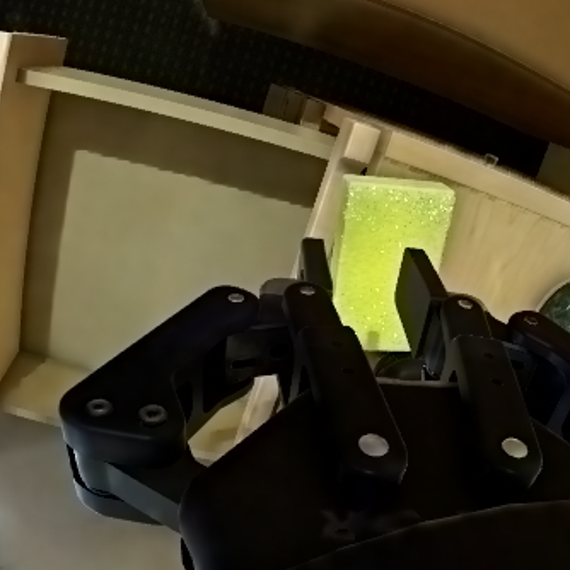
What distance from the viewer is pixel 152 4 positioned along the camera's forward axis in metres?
0.84

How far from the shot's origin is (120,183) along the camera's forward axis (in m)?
0.47

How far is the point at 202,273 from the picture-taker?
51.9 cm

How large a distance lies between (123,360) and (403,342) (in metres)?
0.26

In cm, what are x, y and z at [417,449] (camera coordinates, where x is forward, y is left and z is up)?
(8.4, -2.3, -2.9)

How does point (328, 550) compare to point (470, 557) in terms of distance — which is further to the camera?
point (328, 550)

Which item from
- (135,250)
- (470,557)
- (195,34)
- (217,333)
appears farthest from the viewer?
(195,34)

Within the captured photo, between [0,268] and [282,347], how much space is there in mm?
392

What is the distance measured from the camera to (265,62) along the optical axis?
91.9 centimetres

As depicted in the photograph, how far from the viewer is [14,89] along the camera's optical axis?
33.4 cm

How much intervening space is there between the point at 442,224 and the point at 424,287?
168mm

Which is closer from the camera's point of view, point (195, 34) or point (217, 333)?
point (217, 333)

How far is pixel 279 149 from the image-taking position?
47.3cm

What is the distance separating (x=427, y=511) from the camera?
72 mm

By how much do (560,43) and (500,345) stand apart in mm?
327

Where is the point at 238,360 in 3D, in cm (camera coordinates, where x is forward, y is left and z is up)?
(12.3, 1.2, -1.9)

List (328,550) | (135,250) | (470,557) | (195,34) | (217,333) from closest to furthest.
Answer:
(470,557)
(328,550)
(217,333)
(135,250)
(195,34)

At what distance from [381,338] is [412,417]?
0.786ft

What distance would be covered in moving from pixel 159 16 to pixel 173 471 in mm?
974

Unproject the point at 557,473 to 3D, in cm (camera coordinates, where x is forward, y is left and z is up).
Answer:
(7.9, -5.0, -3.5)

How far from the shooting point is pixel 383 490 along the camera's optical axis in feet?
0.24

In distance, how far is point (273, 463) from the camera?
7.9 centimetres

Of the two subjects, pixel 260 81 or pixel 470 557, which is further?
pixel 260 81
